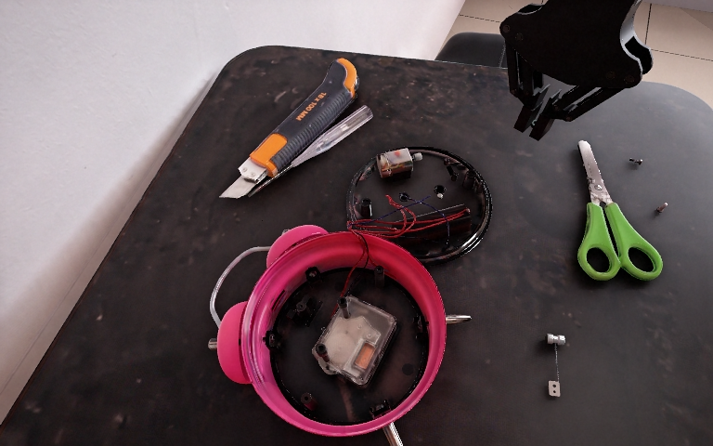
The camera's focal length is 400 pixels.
[INFO] the surface at (506,320)-the clear tester screwdriver @ (356,121) closer to camera: The surface at (506,320).
[INFO] the small silver cylinder @ (561,338) vs the surface at (313,160) nearer: The small silver cylinder @ (561,338).
[INFO] Euclidean distance the surface at (313,160) to the surface at (330,417): 9 inches.
